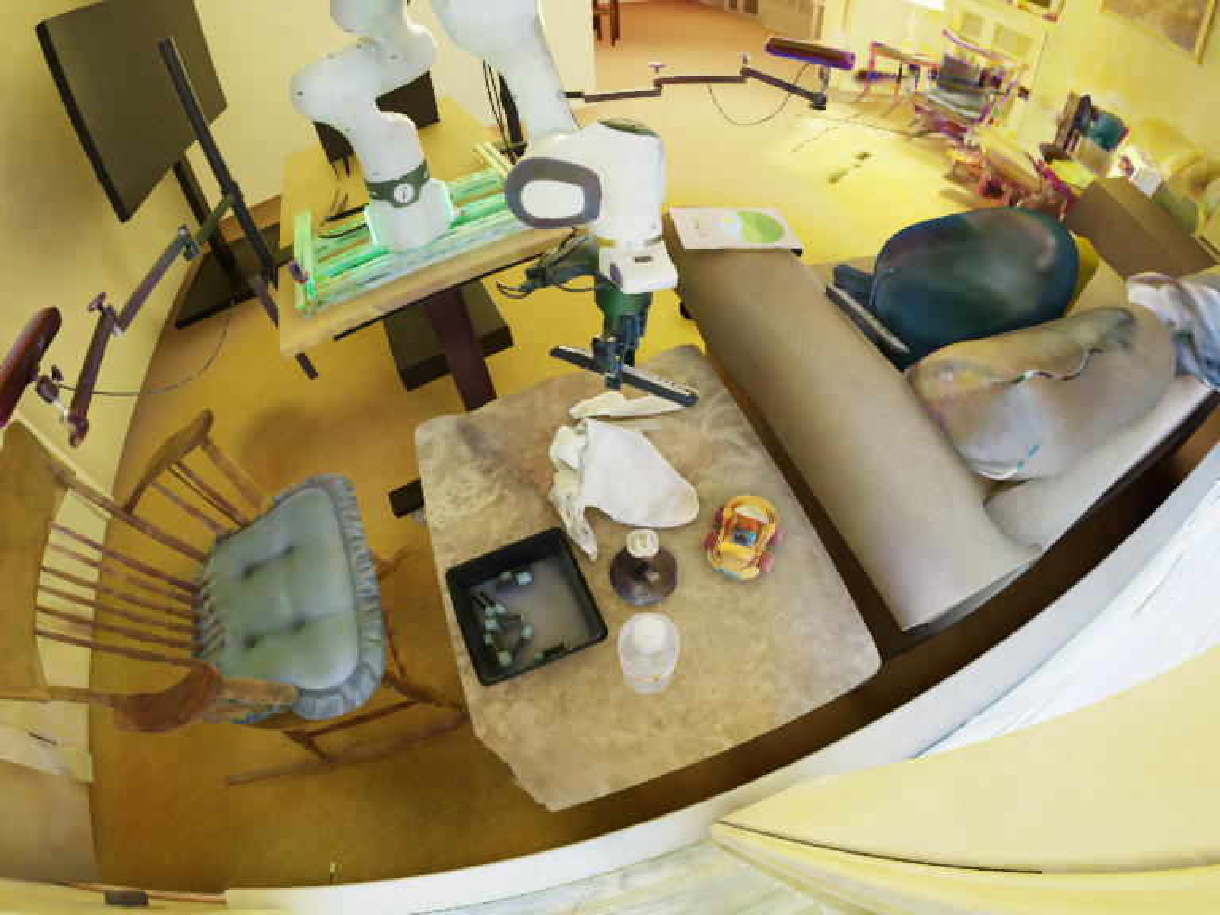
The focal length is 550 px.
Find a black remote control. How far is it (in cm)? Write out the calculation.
Location: (675, 396)
Opposite edges: (622, 373), (696, 401)
Size in pixels = √((696 − 622)² + (401 − 373)²) = 79 px
Actual size ≈ 10.7 cm
Depth = focal length × actual size / size in pixels = 550 × 10.7 / 79 = 74.5 cm
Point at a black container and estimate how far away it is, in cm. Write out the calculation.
Location: (583, 626)
Opposite edges: (460, 631), (586, 581)
Size in pixels = √((586 − 460)² + (631 − 581)²) = 136 px
Actual size ≈ 17.2 cm
Depth = focal length × actual size / size in pixels = 550 × 17.2 / 136 = 69.6 cm
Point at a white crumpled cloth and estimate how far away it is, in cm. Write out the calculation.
Location: (639, 490)
Opposite edges: (552, 503), (663, 458)
Size in pixels = √((663 − 552)² + (503 − 458)²) = 120 px
Actual size ≈ 17.4 cm
Depth = focal length × actual size / size in pixels = 550 × 17.4 / 120 = 79.8 cm
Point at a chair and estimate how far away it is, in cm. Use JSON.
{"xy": [26, 488], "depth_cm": 55.1}
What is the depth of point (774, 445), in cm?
119.3
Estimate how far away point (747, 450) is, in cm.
83.6
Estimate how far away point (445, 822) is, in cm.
100.2
